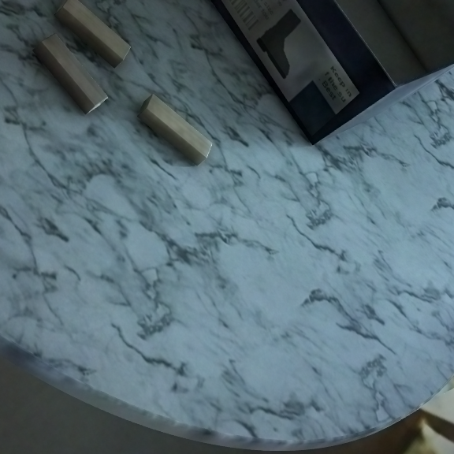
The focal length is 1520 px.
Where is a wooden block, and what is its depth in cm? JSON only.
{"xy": [80, 94], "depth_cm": 136.4}
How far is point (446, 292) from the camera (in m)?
1.60
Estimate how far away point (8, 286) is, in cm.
120.4
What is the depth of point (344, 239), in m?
1.53
